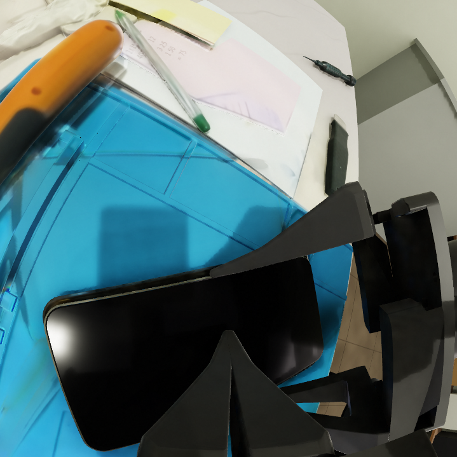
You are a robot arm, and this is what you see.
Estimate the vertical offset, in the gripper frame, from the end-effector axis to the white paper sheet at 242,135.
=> 3.7 inches up
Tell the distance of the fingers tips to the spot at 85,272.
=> 3.0 inches
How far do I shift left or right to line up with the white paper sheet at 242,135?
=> 0.5 inches right
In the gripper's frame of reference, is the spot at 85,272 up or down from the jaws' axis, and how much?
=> 1.3 inches up
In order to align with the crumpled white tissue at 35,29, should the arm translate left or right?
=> left
